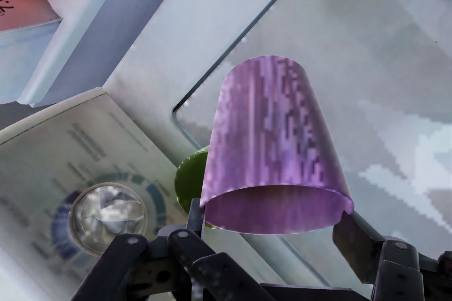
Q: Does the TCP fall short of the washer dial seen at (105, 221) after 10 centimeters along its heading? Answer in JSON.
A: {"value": false}
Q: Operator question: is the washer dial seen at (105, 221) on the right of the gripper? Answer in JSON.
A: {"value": false}
